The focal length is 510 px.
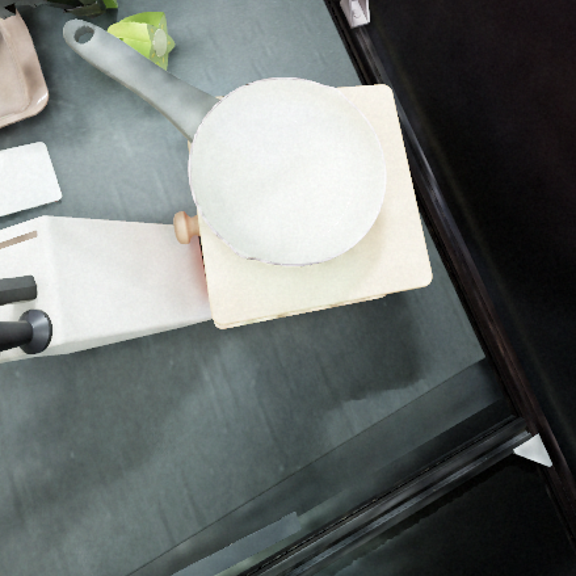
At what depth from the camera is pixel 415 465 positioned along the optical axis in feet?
1.48

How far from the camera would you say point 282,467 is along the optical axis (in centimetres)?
43.6

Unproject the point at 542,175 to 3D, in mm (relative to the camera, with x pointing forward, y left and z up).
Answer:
(323, -173, 76)

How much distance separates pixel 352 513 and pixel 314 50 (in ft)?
1.33

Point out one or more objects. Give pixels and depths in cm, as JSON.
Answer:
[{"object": "toy sharpening steel", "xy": [37, 339], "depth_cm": 28.9}, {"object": "white frying pan", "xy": [307, 204], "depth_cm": 33.6}]

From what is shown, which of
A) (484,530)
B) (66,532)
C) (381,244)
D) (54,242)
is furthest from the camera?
(484,530)

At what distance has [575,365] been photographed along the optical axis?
1.253ft

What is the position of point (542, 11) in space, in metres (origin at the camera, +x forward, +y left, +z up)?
(0.262, -0.147, 0.159)

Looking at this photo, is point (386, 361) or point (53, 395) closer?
point (53, 395)

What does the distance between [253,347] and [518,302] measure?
0.22 m

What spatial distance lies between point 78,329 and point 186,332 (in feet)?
0.45

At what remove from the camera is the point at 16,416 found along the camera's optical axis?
0.42 metres

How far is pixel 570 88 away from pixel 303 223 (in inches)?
7.16

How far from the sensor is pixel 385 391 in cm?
45.1

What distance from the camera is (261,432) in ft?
1.43

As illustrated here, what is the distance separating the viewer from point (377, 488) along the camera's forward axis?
0.45 meters

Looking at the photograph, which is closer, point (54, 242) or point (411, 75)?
point (54, 242)

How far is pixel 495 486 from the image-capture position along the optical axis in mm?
458
